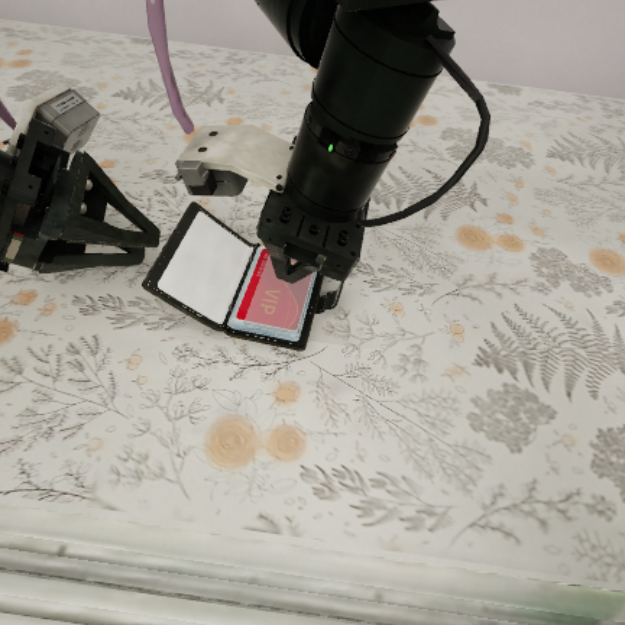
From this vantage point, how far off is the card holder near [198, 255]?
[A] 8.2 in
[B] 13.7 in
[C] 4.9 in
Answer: B
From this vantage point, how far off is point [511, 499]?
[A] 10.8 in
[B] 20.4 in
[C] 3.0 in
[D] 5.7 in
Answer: A
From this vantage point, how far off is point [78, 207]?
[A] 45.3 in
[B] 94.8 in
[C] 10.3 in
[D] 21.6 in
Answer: C
